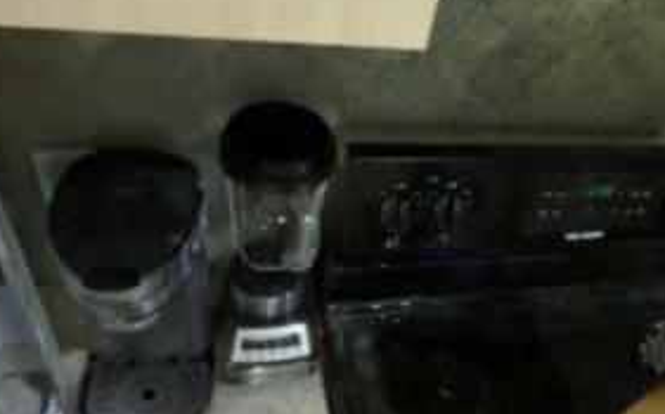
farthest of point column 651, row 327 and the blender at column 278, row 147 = point column 651, row 327
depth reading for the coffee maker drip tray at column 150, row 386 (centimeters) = 78.8
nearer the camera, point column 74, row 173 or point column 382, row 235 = point column 74, row 173
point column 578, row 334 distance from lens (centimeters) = 89.6
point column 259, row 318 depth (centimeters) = 79.2
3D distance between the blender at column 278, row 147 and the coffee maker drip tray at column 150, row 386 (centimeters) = 39.4
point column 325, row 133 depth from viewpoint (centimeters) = 65.9
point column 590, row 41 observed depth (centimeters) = 74.9
